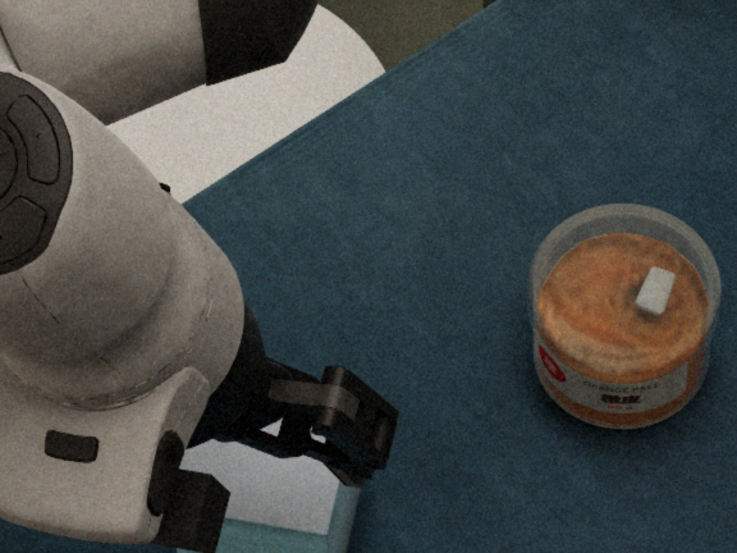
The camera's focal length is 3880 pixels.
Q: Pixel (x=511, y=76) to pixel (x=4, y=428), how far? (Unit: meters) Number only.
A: 0.5
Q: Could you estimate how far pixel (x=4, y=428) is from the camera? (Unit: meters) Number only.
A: 1.5
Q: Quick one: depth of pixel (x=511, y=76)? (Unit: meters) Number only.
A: 1.8
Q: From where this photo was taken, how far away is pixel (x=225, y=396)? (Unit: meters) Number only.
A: 1.5
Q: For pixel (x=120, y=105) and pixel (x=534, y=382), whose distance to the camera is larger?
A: pixel (x=534, y=382)
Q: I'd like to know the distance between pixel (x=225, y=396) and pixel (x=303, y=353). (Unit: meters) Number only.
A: 0.3
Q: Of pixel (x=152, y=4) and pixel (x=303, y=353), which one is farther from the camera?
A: pixel (x=303, y=353)
